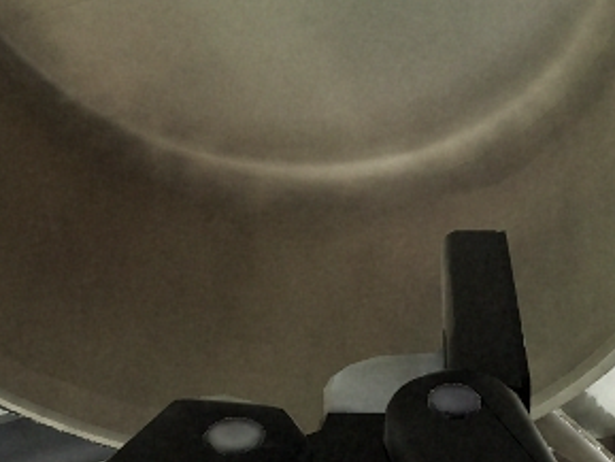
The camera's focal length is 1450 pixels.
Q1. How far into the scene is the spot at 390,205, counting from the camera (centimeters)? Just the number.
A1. 27.3

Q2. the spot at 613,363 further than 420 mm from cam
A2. No.

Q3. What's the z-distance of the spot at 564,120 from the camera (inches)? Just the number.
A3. 9.8

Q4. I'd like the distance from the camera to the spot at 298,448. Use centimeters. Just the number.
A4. 11.7

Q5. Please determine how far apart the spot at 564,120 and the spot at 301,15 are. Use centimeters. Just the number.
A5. 5.0

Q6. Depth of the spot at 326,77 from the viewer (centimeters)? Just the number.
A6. 26.6

